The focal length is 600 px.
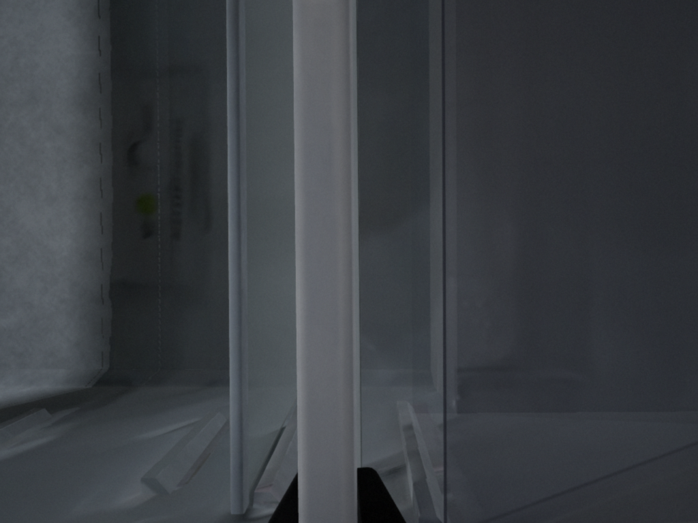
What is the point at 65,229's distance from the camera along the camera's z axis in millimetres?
665

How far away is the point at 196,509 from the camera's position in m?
0.343

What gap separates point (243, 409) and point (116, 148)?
442 mm

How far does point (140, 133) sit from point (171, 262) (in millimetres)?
146

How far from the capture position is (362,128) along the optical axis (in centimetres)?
65.3

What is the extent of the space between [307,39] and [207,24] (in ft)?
2.107

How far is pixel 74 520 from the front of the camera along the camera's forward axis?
0.330 meters

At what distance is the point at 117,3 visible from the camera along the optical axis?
2.165 ft

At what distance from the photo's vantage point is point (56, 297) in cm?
66.6

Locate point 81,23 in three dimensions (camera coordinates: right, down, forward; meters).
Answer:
(-0.294, -0.262, 0.662)

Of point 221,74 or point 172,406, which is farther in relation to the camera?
point 221,74

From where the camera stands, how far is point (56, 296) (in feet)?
2.185

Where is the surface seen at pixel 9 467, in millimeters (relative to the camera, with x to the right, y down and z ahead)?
(-232, 141, 411)

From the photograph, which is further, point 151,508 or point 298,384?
point 151,508

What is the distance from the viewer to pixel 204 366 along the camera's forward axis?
2.168ft

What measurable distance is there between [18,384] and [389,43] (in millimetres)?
545

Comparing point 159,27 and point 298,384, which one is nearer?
point 298,384
